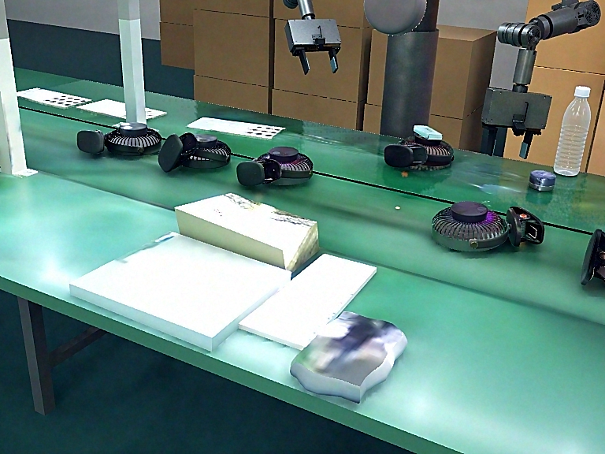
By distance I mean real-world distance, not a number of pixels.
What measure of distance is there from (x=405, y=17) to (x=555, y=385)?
0.914 meters

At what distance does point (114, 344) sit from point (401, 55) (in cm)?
132.6

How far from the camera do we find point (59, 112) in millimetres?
2198

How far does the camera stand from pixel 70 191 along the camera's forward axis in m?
1.579

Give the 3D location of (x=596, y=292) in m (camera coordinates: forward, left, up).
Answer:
(1.240, -0.534, -0.119)

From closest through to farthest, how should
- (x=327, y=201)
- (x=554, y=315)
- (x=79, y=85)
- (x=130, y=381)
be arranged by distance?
(x=554, y=315) < (x=327, y=201) < (x=130, y=381) < (x=79, y=85)

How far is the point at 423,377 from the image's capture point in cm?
97.9

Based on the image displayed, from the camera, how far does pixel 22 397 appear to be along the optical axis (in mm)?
2029

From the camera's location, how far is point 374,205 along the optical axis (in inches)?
62.45

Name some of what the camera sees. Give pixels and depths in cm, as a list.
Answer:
- black fan (459, 229): 136.3 cm
- thin white slab (322, 284): 119.8 cm

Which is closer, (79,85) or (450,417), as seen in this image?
(450,417)

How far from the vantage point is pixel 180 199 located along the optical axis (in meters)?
1.575

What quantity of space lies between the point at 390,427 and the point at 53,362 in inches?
53.26

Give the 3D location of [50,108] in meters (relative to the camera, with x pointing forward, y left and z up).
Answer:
(2.237, 0.826, 0.388)

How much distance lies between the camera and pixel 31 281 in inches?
46.90

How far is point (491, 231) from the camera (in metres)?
1.360

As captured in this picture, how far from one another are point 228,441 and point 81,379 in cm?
54.4

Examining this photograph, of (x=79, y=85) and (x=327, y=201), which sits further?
(x=79, y=85)
